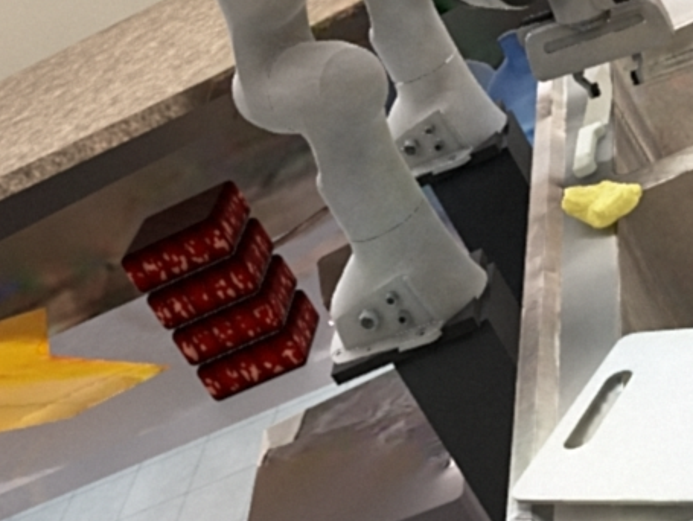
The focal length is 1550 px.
Question: how far away is point x=402, y=410 from the camera in this shot
Answer: 3.40 m

Question: Is point x=348, y=441 nearer to the camera than the white cutting board at x=678, y=442, or the other way round?
Answer: the white cutting board at x=678, y=442

Question: distance from camera to point x=294, y=416?
Answer: 3.65 m

Question: depth from camera for point x=351, y=349
Answer: 2.00 m

Question: Depth estimate for point x=547, y=128, please.
Answer: 2.28 m

Question: So how far away from us is point x=690, y=262 in this picture?
Answer: 2.03 m

